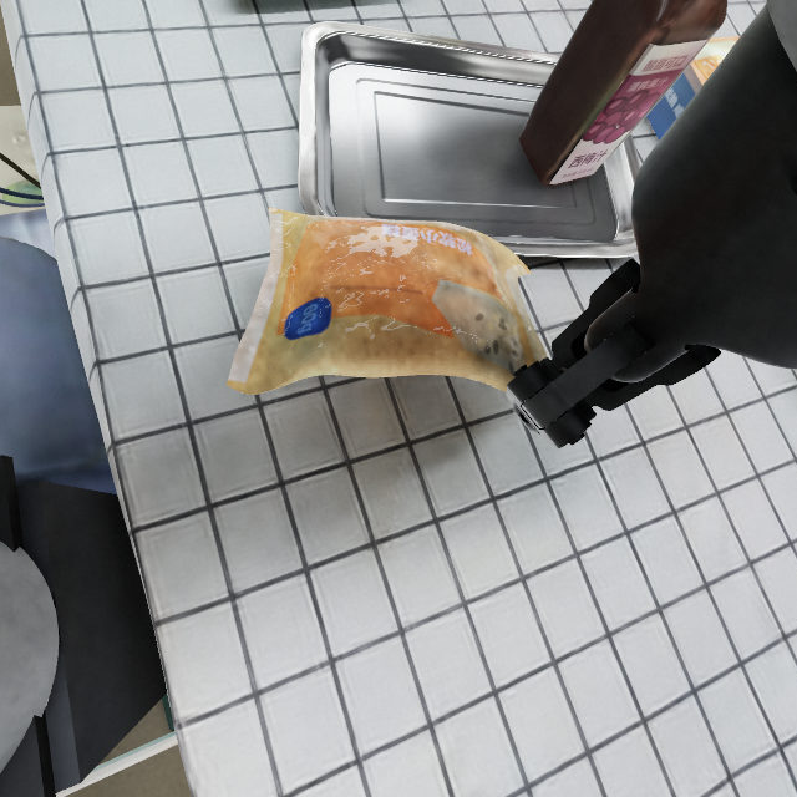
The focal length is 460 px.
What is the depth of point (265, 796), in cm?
21.5
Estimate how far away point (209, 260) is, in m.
0.282
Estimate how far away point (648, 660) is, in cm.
26.8
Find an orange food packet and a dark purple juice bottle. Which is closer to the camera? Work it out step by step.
Orange food packet: pixel (371, 283), depth ≈ 21.1 cm
Dark purple juice bottle: pixel (609, 80), depth ≈ 26.3 cm
Depths: 21.1 < 26.3
Answer: orange food packet
